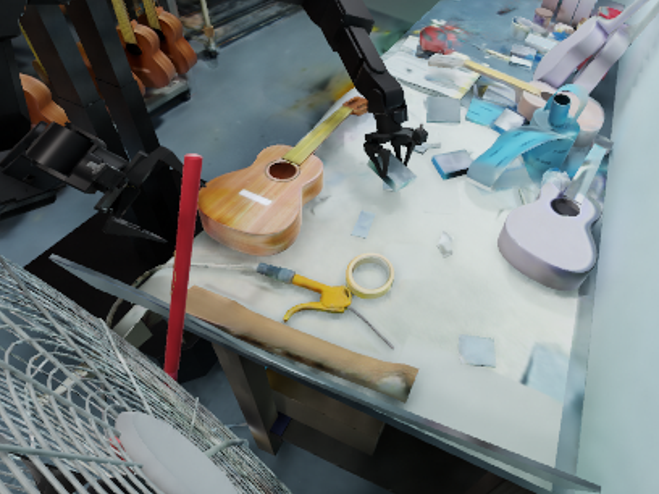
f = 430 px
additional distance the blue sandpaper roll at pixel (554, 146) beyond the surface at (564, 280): 181 mm
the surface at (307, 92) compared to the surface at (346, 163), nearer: The surface at (346, 163)
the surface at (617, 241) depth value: 822 mm
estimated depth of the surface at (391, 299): 889 mm
